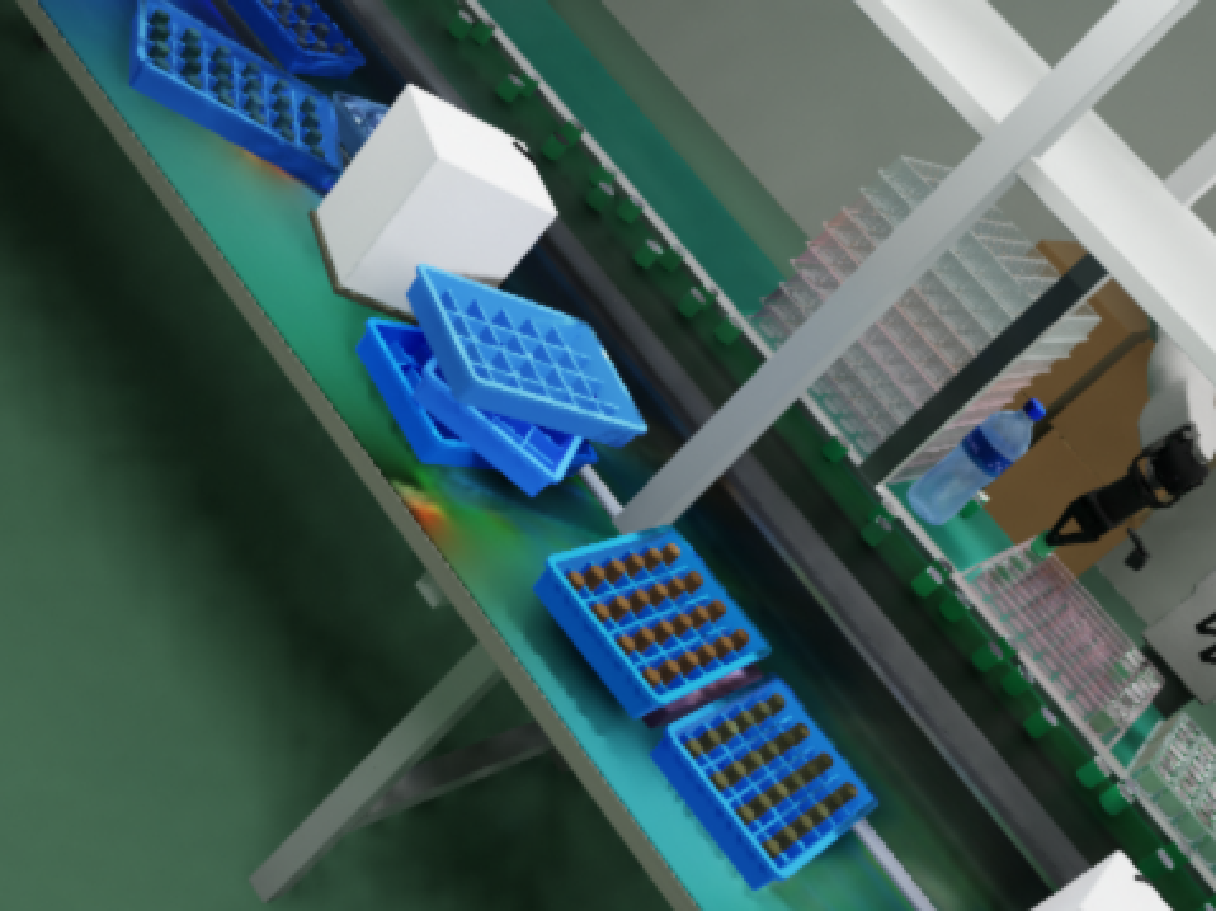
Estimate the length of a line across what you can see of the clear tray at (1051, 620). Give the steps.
Actual size ≈ 30.6 cm
Opposite edges: (994, 555), (1137, 719)
Size in the image = √((1137 − 994)² + (719 − 555)²) = 218 px
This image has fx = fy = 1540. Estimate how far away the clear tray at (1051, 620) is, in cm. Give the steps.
Distance from the camera = focal length × actual size / size in the image = 1540 × 30.6 / 218 = 216.2 cm
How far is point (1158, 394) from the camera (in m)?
2.35
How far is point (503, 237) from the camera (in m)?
1.61
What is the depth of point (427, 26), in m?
2.37
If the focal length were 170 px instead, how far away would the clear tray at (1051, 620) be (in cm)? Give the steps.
Distance from the camera = focal length × actual size / size in the image = 170 × 30.6 / 218 = 23.9 cm
